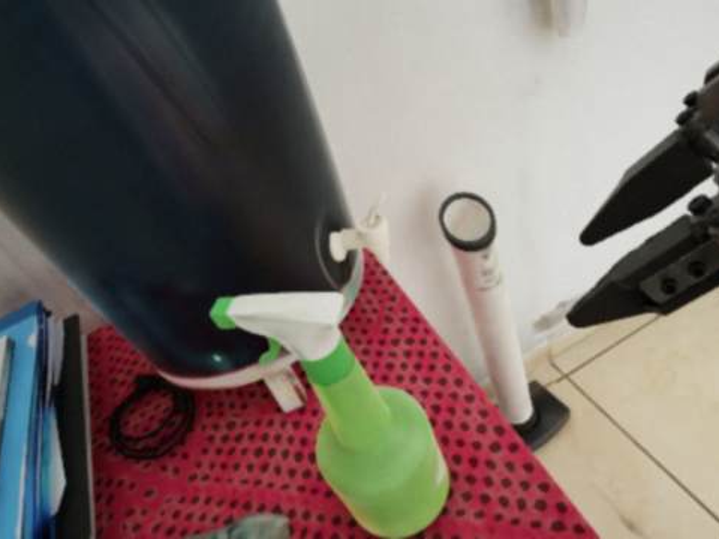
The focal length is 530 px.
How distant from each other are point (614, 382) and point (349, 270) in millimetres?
978

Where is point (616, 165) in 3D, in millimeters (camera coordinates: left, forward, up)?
(-514, 1042, 208)

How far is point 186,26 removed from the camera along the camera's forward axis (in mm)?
306

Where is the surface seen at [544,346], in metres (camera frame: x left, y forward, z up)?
(-0.449, 1.268, -0.187)

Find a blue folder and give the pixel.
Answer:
[47,509]

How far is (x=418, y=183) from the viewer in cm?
86.9

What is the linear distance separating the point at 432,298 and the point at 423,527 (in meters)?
0.665

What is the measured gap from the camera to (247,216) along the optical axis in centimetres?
37.8

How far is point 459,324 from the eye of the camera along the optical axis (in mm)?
1102

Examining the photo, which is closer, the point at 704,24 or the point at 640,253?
the point at 640,253

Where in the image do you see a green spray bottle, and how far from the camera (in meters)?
(375, 428), 0.336 meters

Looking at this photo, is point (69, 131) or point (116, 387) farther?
point (116, 387)

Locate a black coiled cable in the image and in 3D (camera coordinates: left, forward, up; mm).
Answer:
[147, 381], at (231, 588, -122)

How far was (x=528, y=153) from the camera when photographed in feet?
3.054

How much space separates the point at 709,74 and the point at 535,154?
0.772 meters

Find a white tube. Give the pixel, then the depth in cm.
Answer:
(484, 285), 86.3 cm

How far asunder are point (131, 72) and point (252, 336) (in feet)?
0.721

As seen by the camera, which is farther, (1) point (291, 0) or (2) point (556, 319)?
(2) point (556, 319)

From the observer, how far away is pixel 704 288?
162 millimetres

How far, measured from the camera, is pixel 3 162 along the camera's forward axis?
327 millimetres

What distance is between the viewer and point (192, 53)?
312mm
